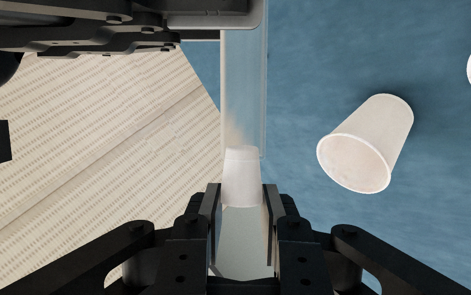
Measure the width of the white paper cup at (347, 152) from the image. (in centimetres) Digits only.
6.3
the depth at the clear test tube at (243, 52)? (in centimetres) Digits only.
13.3
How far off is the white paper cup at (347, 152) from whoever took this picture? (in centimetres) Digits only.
35.5
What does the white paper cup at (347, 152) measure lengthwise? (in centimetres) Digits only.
10.5
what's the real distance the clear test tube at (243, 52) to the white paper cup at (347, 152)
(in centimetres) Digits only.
25.7
